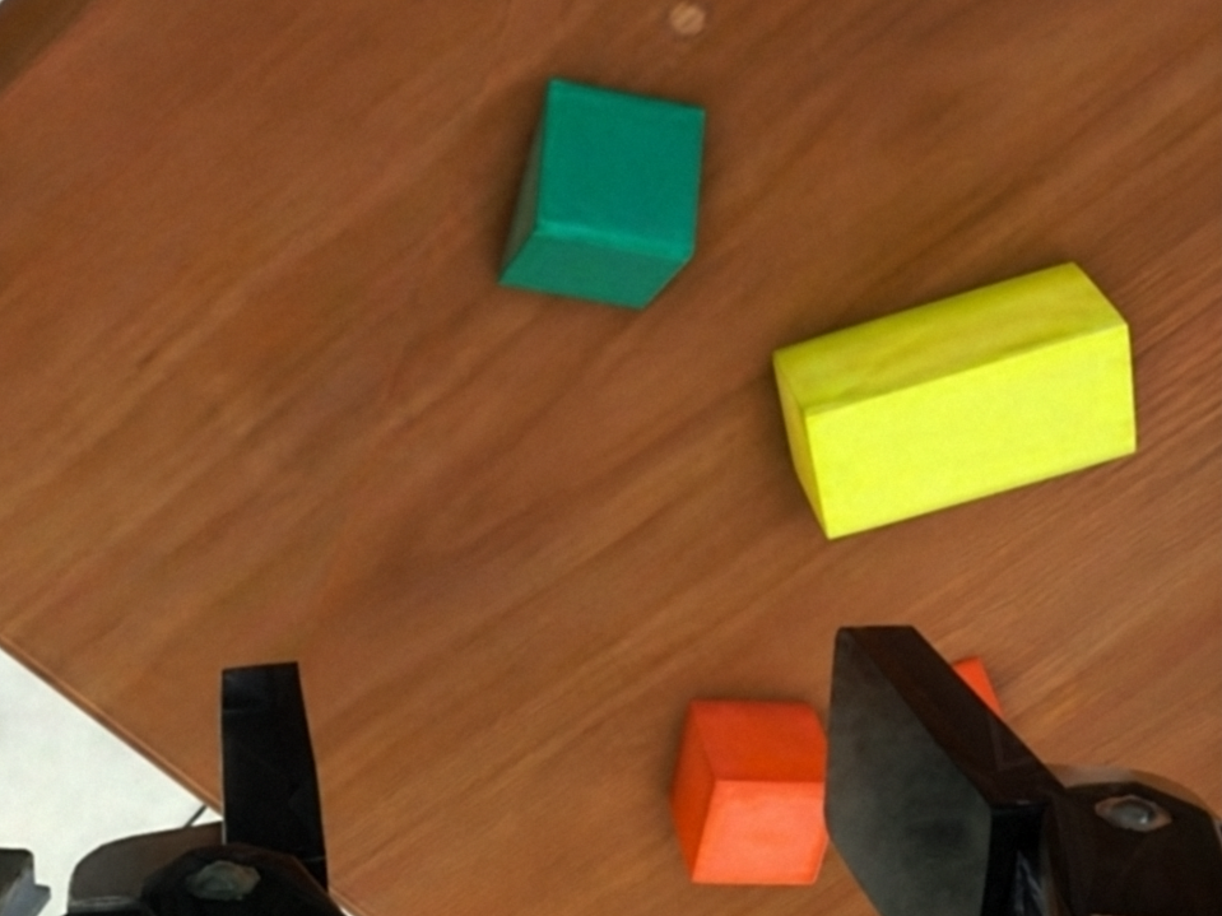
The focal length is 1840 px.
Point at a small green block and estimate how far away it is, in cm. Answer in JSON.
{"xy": [567, 224], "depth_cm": 32.3}
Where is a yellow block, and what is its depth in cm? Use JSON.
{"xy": [944, 417], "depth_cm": 34.2}
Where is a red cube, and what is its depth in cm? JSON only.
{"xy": [762, 775], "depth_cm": 39.5}
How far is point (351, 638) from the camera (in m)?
0.399
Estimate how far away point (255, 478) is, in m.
0.373
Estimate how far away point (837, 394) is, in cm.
34.3
